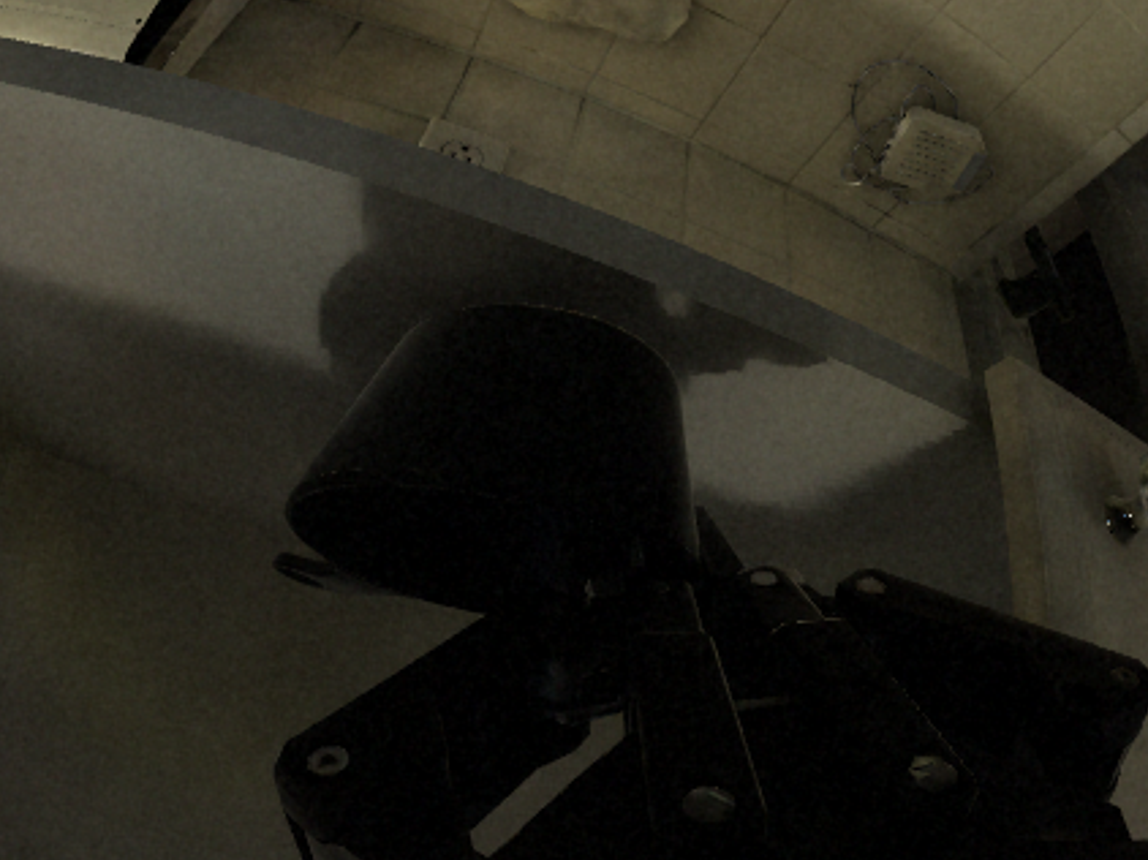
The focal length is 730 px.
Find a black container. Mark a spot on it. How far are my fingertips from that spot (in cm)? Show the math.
Where the fingertips would meet: pixel (666, 544), depth ≈ 16.9 cm
Black container: pixel (420, 469), depth ≈ 11.9 cm
Forward = object depth - fingertip depth = 11.9 - 16.9 = -5.0 cm
Right of the fingertips ≈ -4.7 cm
Down from the fingertips ≈ -2.0 cm
Total distance = √(forward² + right² + down²) = √((-5.0)² + (-4.7)² + (-2.0)²) = 7.1 cm
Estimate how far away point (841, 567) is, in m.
0.301
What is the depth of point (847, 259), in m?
0.678
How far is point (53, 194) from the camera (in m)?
0.156
